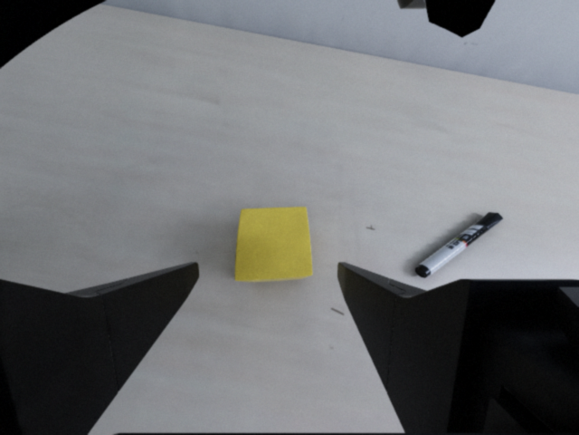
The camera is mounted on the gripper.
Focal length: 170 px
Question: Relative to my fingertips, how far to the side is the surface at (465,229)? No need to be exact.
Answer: right: 25 centimeters

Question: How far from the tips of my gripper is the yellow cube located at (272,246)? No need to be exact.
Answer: ~4 centimeters

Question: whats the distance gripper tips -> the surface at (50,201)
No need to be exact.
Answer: ~28 centimeters

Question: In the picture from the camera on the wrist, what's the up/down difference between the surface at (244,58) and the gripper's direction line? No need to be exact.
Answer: up: 29 centimeters

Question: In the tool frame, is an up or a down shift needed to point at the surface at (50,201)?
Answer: up

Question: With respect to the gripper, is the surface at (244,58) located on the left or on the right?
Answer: left

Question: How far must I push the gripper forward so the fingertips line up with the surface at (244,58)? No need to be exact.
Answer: ~26 centimeters

